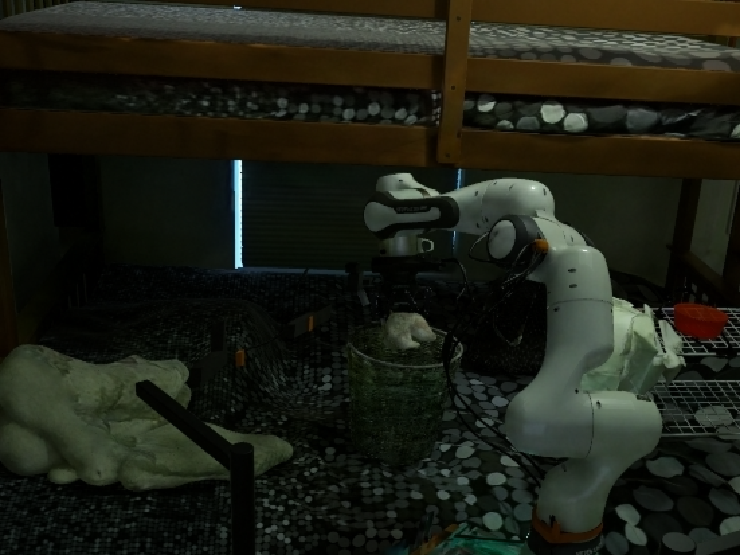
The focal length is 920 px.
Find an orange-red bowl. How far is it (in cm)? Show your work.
Pixel: (701, 315)
Endpoints: (674, 314), (723, 327)
Size in the image = sqrt((723 - 674)^2 + (327 - 314)^2) = 51 px
Physical size: about 10.7 cm
Depth = focal length * physical size / size in the image = 920 * 10.7 / 51 = 193.0 cm
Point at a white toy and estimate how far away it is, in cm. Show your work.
Pixel: (415, 329)
Endpoints: (407, 349), (410, 313)
Size in the image = sqrt((410 - 407)^2 + (349 - 313)^2) = 36 px
Physical size: about 7.9 cm
Depth = focal length * physical size / size in the image = 920 * 7.9 / 36 = 201.9 cm
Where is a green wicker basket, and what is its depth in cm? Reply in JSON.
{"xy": [421, 445], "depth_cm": 210.1}
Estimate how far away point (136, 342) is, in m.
2.389
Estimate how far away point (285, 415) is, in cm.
228.7
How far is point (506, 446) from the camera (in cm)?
221.8
